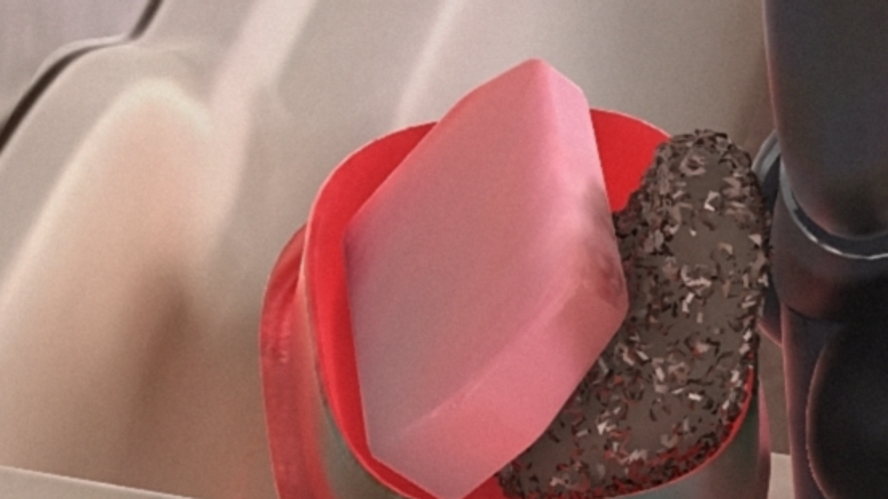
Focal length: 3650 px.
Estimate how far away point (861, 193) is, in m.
0.62
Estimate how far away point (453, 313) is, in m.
0.70
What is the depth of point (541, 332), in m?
0.68
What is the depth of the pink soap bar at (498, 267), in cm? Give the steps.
Actual size ≈ 6.8 cm
Edges: (364, 416), (598, 157)
Size in the image = √((598 - 364)² + (416 - 157)²) = 349 px
Distance = focal length · actual size / size in the image = 3650 · 6.8 / 349 = 71.1 cm
